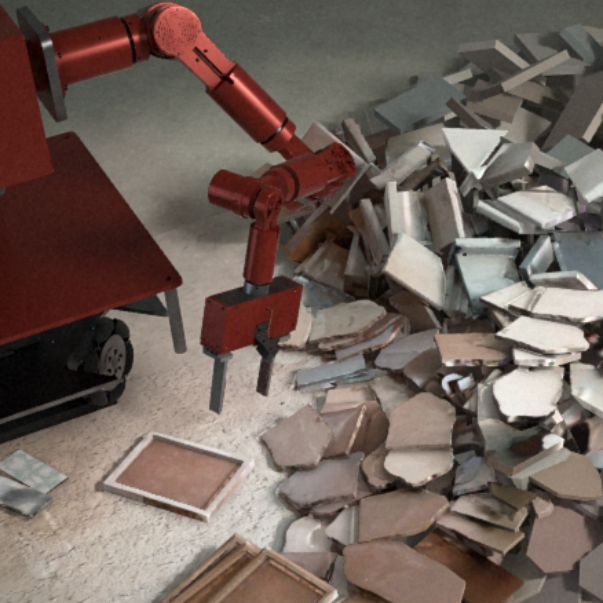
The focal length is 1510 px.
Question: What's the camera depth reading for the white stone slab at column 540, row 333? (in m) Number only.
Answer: 2.26

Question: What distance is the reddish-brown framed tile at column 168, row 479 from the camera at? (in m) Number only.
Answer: 2.28

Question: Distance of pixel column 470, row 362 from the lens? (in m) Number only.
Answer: 2.25

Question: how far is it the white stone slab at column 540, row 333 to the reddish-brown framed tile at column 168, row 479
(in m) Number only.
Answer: 0.60

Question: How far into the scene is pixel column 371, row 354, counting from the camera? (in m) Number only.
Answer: 2.49

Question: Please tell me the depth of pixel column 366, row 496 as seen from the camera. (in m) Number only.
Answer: 2.16

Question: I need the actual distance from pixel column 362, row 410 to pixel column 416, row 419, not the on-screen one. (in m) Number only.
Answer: 0.09

